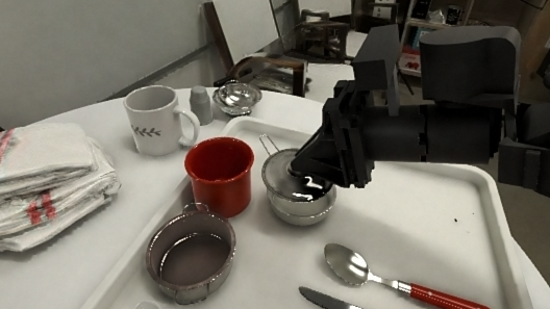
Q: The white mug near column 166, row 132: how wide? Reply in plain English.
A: That'd be about 10 centimetres.
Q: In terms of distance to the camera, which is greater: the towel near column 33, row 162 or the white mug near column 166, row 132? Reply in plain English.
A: The white mug lies farther out.
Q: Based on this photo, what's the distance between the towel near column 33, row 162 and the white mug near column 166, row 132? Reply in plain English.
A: About 17 centimetres.
